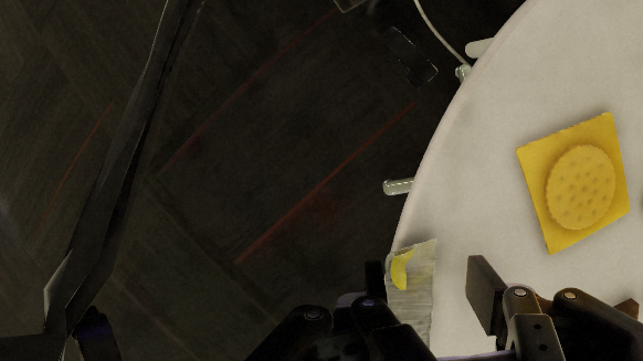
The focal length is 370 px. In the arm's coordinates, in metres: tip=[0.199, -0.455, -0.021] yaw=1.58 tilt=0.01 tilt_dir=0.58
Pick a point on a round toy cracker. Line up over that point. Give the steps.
Round toy cracker: pixel (569, 205)
Spot straight below the gripper: (417, 259)
Gap right in the image ≈ 0.082 m
Gap up in the image ≈ 0.027 m
Image right, in the arm's axes = (cos(yaw), sin(yaw)) = (cos(1.58), sin(1.58)) = (-0.009, 1.000)
Image up, in the arm's axes = (-sin(yaw), cos(yaw)) = (-1.000, -0.009)
Move = gap right * image right + gap up * image up = 0.082 * (-0.009, 1.000) + 0.027 * (-1.000, -0.009) = (-0.028, 0.082) m
Target = tip + move = (0.199, -0.455) + (-0.028, 0.082) = (0.171, -0.373) m
Distance to move = sqrt((-0.028)^2 + 0.082^2) = 0.087 m
Lined up before the move (within 0.02 m)? 0.087 >= 0.02, so no
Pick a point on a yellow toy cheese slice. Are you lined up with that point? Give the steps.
Yellow toy cheese slice: pixel (529, 158)
Spot straight below the gripper: (417, 259)
Gap right in the image ≈ 0.057 m
Gap up in the image ≈ 0.051 m
Image right, in the arm's axes = (cos(yaw), sin(yaw)) = (cos(1.58), sin(1.58)) = (-0.009, 1.000)
Image up, in the arm's axes = (-sin(yaw), cos(yaw)) = (-1.000, -0.009)
Move = gap right * image right + gap up * image up = 0.057 * (-0.009, 1.000) + 0.051 * (-1.000, -0.009) = (-0.052, 0.057) m
Target = tip + move = (0.199, -0.455) + (-0.052, 0.057) = (0.147, -0.398) m
Distance to move = sqrt((-0.052)^2 + 0.057^2) = 0.077 m
Lined up (within 0.02 m)? 0.077 >= 0.02, so no
